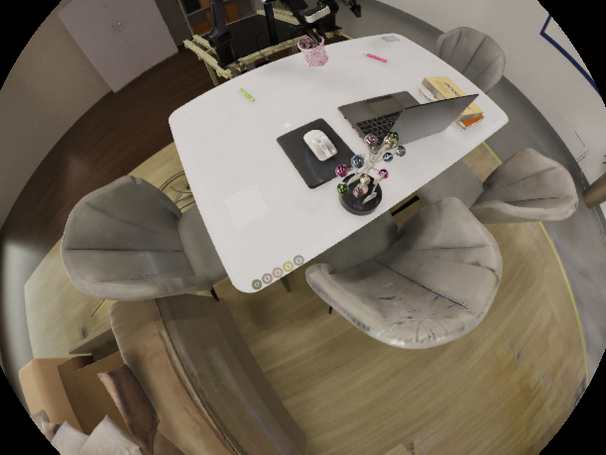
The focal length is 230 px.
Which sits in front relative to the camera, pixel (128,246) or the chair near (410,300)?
The chair near (410,300).
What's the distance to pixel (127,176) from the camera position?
~23.9 in.
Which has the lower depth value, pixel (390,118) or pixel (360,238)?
Pixel (390,118).
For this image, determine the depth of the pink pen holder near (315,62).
~25.5 in.
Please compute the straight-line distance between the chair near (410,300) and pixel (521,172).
~31.1 in.
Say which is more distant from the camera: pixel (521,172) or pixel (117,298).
Pixel (521,172).
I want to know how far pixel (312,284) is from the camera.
~17.9 in.
